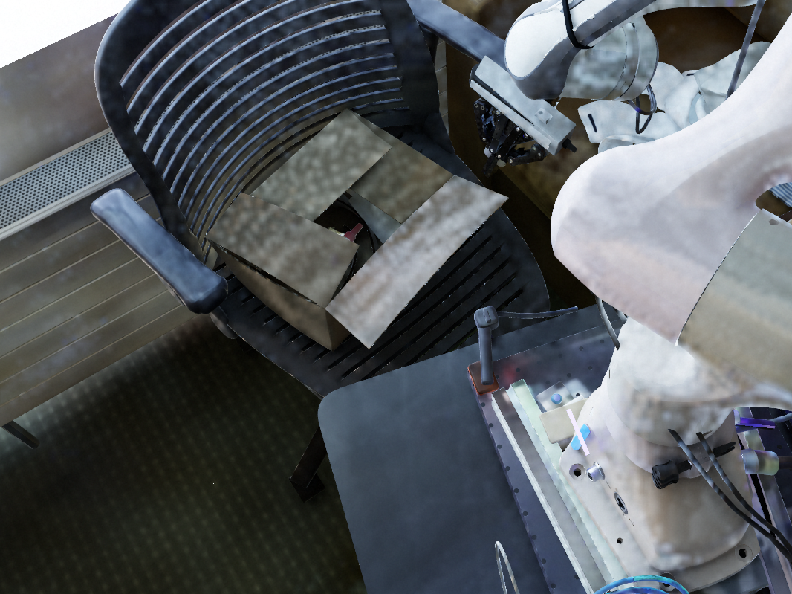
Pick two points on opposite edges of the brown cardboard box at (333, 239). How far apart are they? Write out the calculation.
Physical size ~ 32.6 cm
Opposite edges: (270, 308), (416, 150)
Apparent size = sqrt((416 - 270)**2 + (308 - 150)**2) = 215 px
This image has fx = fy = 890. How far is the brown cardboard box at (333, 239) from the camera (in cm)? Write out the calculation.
Distance = focal length * physical size / apparent size = 890 * 32.6 / 215 = 134.9 cm
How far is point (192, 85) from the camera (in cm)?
120.8
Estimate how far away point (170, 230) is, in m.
1.209
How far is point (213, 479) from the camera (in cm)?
171.9
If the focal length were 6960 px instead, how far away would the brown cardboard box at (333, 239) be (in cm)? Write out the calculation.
Distance = focal length * physical size / apparent size = 6960 * 32.6 / 215 = 1055.3 cm
